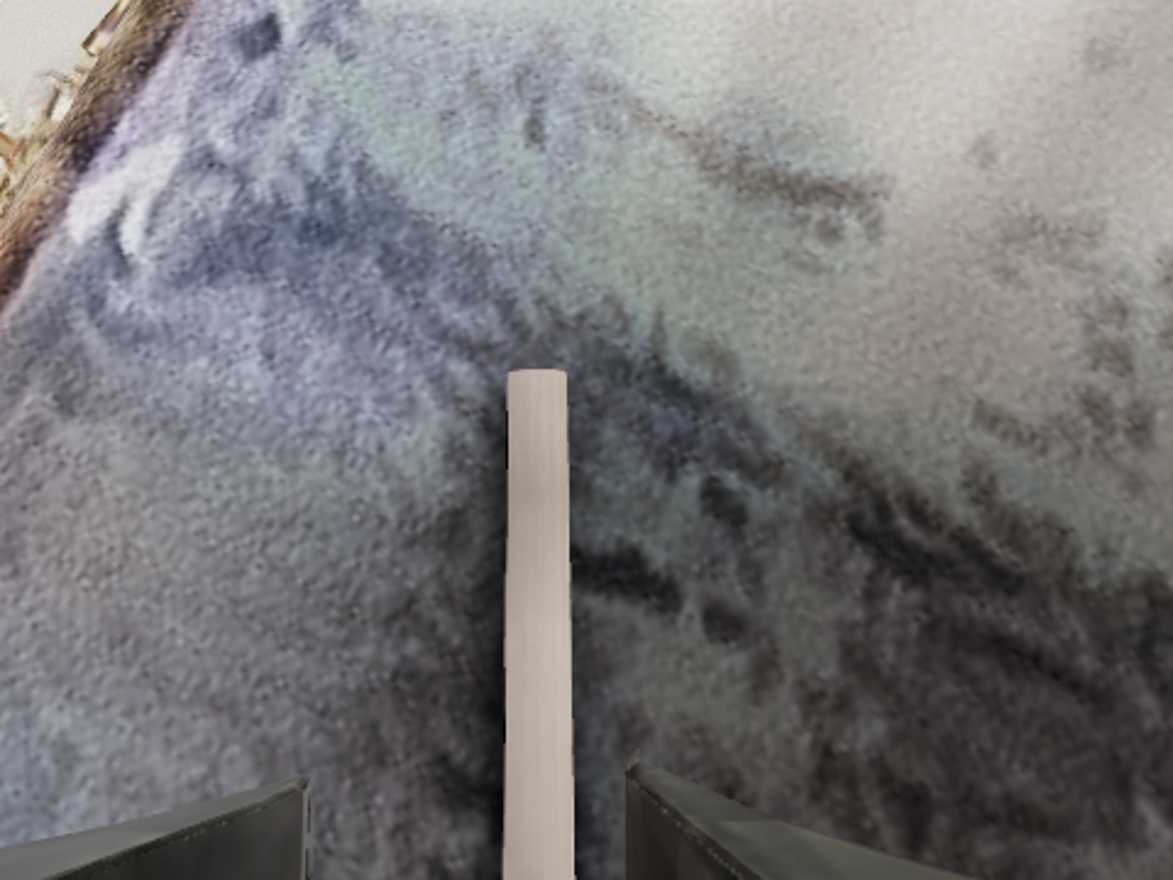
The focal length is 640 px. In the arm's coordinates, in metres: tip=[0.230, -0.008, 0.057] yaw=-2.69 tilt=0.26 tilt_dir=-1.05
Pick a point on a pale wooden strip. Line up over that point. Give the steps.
Pale wooden strip: at (531, 812)
Where the gripper would land: (490, 765)
Offset right in the picture ≈ 0.008 m
Offset up in the picture ≈ -0.005 m
Picture right, in the arm's axes = (cos(yaw), sin(yaw)) = (cos(-2.69), sin(-2.69)) = (-0.900, -0.436)
Picture up, in the arm's axes = (-sin(yaw), cos(yaw)) = (0.436, -0.900)
Move = offset right × picture right + offset up × picture up = 0.008 × (-0.900, -0.436) + (-0.005) × (0.436, -0.900) = (-0.009, 0.001) m
Goal = tip + move = (0.230, -0.008) + (-0.009, 0.001) = (0.221, -0.007) m
Length of the move = √((-0.009)² + 0.001²) = 0.009 m
Lined up before the move (within 0.02 m)? 0.009 < 0.02, so yes
